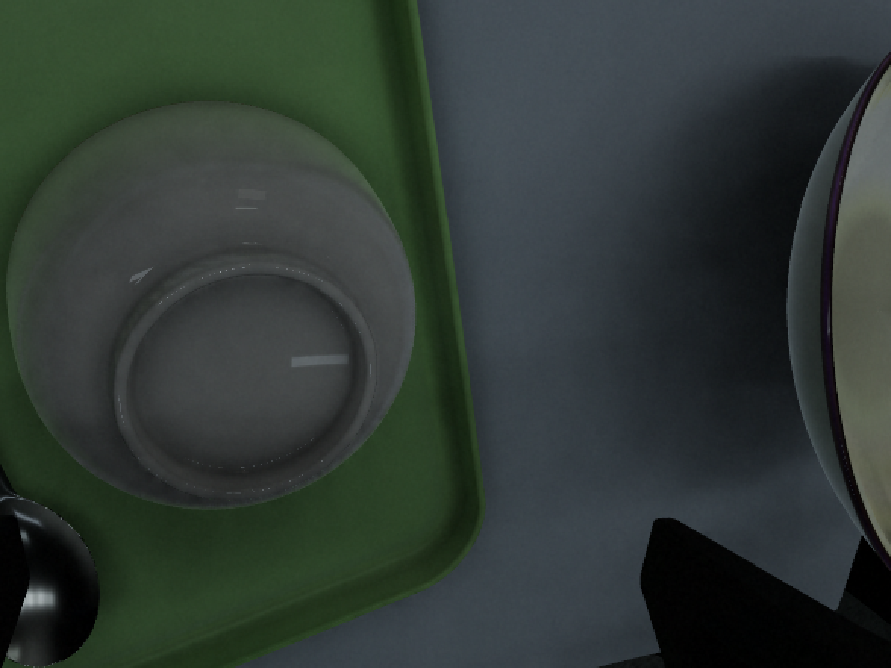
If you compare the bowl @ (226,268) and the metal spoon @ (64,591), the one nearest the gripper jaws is the bowl.
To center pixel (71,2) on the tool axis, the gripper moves 6.9 centimetres to the left and 8.0 centimetres up.
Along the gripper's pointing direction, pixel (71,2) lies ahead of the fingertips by 10.6 centimetres.
